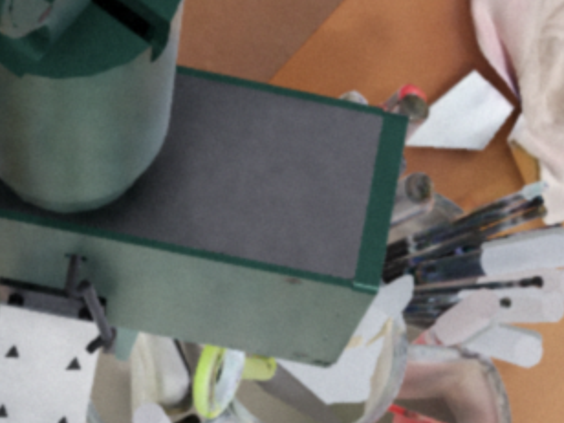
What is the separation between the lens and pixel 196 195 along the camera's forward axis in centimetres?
44.5

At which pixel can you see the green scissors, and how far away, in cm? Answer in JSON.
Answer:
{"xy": [207, 394], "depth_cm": 63.3}

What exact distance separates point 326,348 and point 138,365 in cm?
24.2

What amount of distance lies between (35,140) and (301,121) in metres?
0.09

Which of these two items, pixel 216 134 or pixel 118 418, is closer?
pixel 216 134

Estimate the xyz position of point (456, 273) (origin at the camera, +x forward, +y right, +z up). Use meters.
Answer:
(0.703, 0.062, -0.022)

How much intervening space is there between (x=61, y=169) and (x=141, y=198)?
49 mm

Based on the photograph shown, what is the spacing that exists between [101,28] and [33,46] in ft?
0.04

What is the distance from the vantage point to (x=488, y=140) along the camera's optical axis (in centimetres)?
79.1

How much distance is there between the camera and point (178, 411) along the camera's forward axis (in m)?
0.70

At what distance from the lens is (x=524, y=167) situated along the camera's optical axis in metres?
0.80

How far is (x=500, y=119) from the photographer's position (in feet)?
2.58

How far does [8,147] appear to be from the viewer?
39.3 centimetres

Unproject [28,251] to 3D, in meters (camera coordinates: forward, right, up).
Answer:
(0.464, -0.059, -0.009)

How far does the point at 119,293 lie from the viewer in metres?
0.49

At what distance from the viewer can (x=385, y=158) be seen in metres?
0.45
